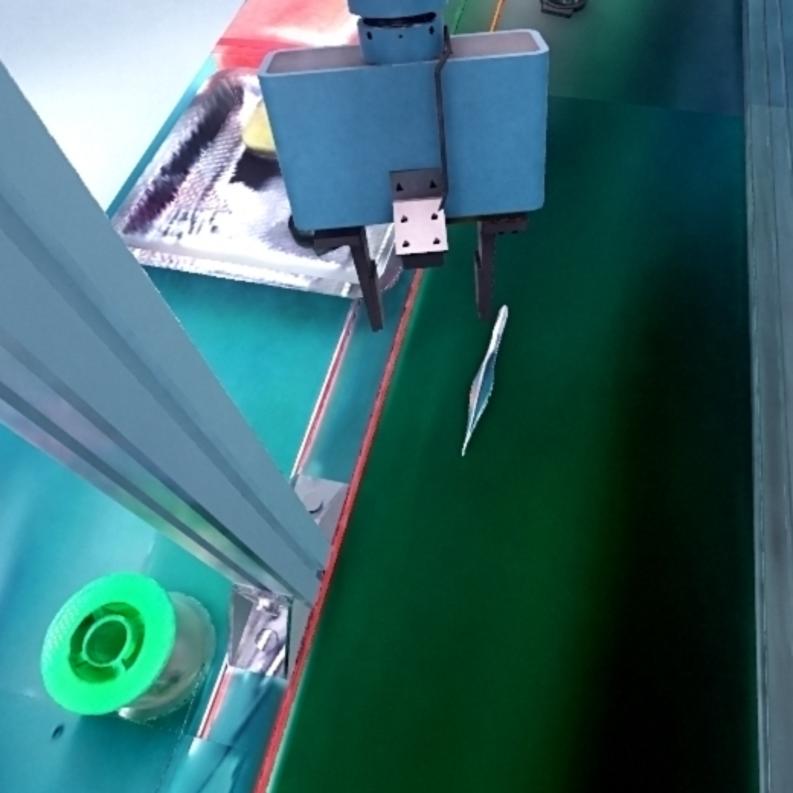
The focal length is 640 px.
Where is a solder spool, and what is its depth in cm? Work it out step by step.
Position in the image: (86, 645)
Edges: (44, 638), (214, 653)
Apparent size = sqrt((214 - 44)^2 + (653 - 638)^2) = 171 px
True size ≈ 8.6 cm
Distance from the camera = focal length * true size / apparent size = 640 * 8.6 / 171 = 32.2 cm
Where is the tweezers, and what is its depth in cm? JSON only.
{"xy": [479, 404], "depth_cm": 44.0}
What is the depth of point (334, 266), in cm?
50.0
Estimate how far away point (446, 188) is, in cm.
33.6
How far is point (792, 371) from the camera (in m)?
0.437
